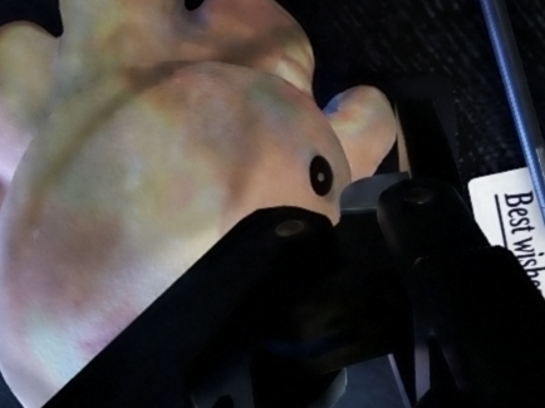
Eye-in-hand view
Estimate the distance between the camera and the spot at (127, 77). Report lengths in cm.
25.2 centimetres.
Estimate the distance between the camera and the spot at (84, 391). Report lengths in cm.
9.6 centimetres.
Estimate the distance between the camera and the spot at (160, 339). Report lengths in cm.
10.2 centimetres.
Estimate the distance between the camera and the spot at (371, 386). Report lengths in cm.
40.3 centimetres.
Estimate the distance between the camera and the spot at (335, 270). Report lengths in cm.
12.1 centimetres.
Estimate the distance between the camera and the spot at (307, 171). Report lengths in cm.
24.5 centimetres.
